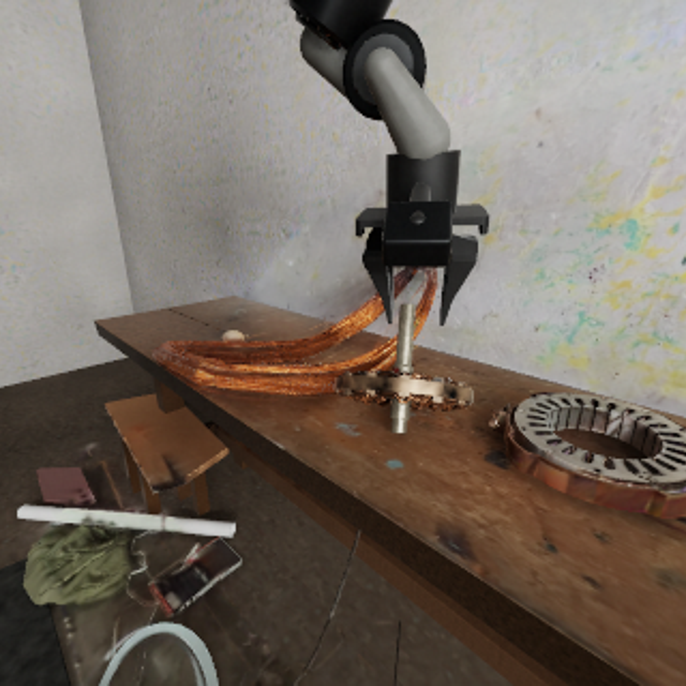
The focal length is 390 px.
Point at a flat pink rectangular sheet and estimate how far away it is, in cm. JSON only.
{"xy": [69, 481], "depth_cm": 108.6}
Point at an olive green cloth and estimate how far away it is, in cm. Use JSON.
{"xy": [54, 560], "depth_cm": 80.7}
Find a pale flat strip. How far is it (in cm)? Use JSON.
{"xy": [204, 663], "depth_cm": 61.8}
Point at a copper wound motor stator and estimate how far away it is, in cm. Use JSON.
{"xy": [393, 382], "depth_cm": 33.3}
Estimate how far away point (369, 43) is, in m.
0.26
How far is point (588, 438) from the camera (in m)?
0.38
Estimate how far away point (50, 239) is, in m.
1.73
